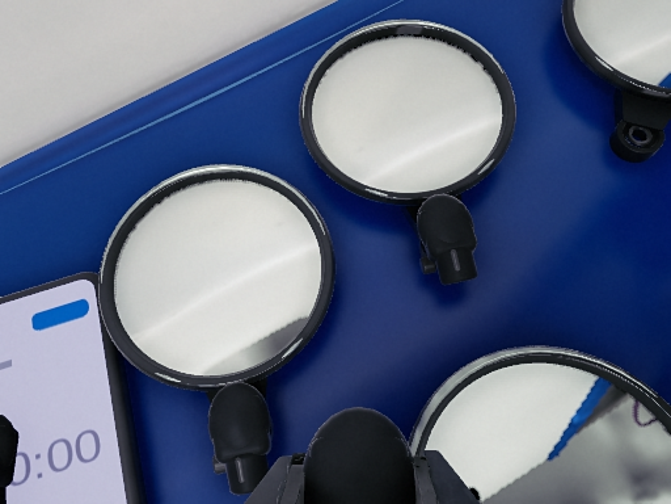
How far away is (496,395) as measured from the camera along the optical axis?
0.495 ft

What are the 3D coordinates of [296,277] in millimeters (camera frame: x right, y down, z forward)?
(-13, 9, 181)

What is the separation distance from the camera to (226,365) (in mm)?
171

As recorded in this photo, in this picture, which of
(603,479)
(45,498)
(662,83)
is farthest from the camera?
(662,83)

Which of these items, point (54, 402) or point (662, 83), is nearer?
point (54, 402)

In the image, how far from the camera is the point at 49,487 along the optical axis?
164mm

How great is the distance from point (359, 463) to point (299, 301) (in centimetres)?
9.8

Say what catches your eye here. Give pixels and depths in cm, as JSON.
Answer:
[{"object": "round mirror", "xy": [260, 281], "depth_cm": 18.0}]

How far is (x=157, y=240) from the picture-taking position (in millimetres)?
187

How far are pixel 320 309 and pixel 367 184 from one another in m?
0.05

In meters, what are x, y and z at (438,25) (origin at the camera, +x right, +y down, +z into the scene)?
(0.040, -0.089, 0.210)

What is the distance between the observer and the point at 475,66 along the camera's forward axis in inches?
8.13

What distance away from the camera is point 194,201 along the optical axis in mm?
193

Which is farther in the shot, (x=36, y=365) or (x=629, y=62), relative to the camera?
(x=629, y=62)

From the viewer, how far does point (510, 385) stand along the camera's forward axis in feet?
0.50

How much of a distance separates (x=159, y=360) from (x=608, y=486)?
0.13 meters

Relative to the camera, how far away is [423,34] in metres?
0.21

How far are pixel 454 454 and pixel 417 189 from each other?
0.292 feet
